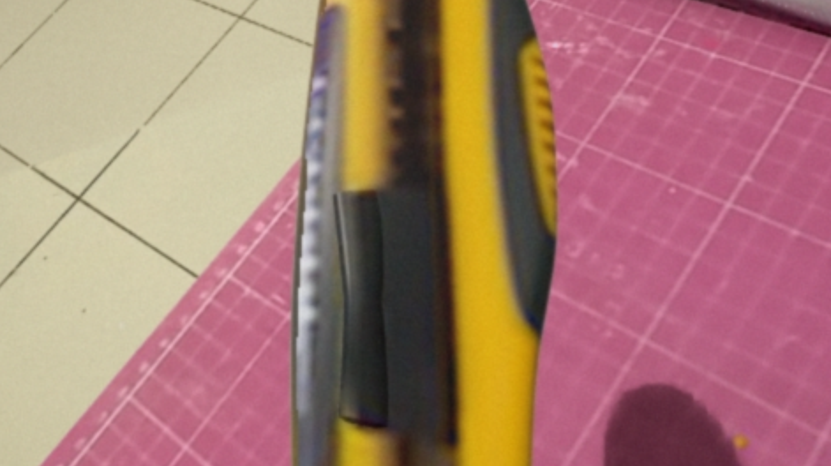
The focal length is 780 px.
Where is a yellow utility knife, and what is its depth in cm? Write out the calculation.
Position in the image: (420, 196)
Edge pixels: (291, 297), (546, 307)
Span in the image = √((546 - 291)² + (307 - 297)²) = 255 px
Physical span ≈ 3.3 cm
Distance from the camera = focal length × physical span / span in the image = 780 × 3.3 / 255 = 10.1 cm
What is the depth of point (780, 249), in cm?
22.2
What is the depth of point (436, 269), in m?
0.102
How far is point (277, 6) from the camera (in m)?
1.528
